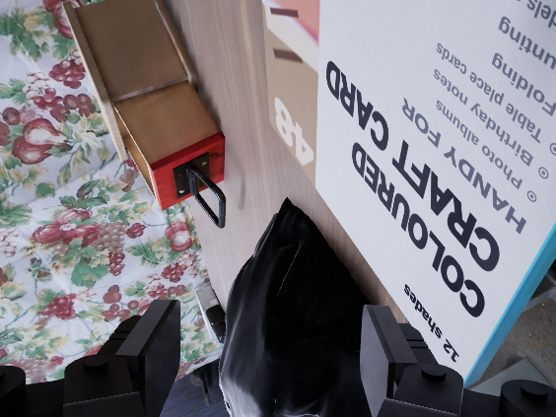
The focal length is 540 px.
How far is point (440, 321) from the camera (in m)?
0.252
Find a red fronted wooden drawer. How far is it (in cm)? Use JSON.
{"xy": [162, 117], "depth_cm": 61.3}
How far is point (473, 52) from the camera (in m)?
0.167
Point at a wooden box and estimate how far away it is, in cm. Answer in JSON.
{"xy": [117, 65], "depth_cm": 62.1}
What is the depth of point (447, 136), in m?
0.195
